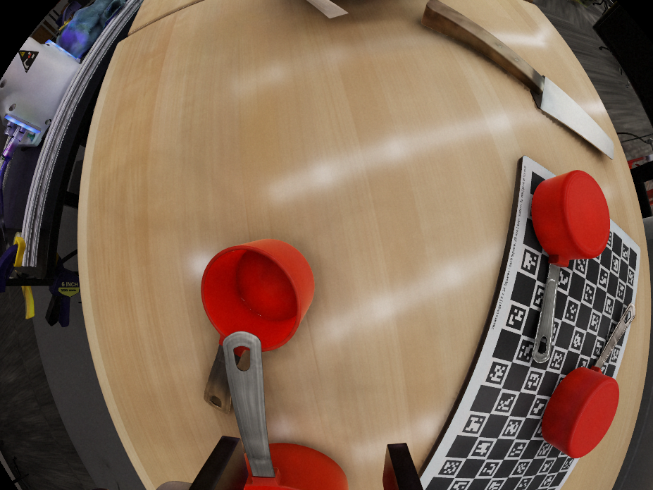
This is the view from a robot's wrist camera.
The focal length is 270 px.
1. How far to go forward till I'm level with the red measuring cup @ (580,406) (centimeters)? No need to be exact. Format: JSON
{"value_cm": 3}
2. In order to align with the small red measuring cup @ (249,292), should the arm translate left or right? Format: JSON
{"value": "left"}
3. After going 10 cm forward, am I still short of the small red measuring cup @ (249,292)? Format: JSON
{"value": false}
